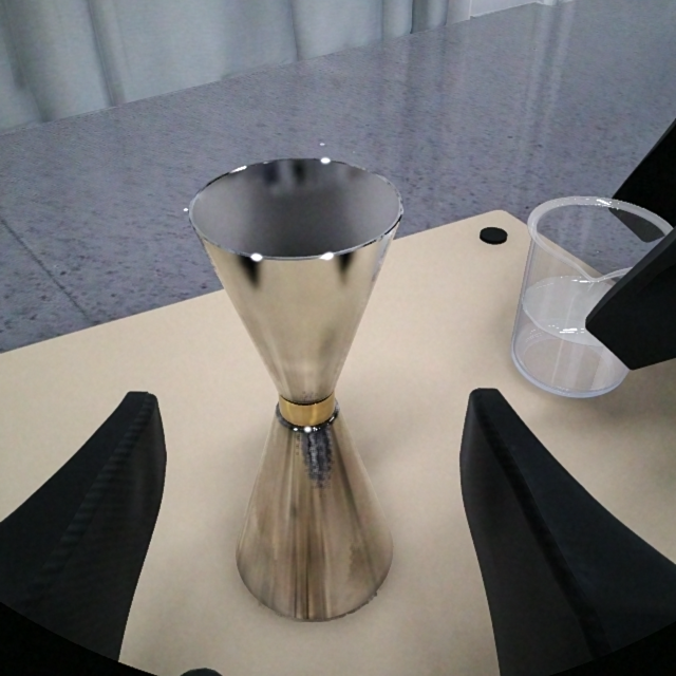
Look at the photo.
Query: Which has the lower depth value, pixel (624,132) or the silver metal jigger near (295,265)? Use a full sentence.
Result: For pixel (624,132) versus the silver metal jigger near (295,265), closer to the camera is the silver metal jigger near (295,265).
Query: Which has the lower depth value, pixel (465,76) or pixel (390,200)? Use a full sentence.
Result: For pixel (465,76) versus pixel (390,200), closer to the camera is pixel (390,200).
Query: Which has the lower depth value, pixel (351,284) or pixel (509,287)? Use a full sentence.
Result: For pixel (351,284) versus pixel (509,287), closer to the camera is pixel (351,284).
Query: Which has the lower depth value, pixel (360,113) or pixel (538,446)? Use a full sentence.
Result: For pixel (360,113) versus pixel (538,446), closer to the camera is pixel (538,446).
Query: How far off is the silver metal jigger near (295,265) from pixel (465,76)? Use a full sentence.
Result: The direct distance between pixel (465,76) and the silver metal jigger near (295,265) works out to 21.3 in.
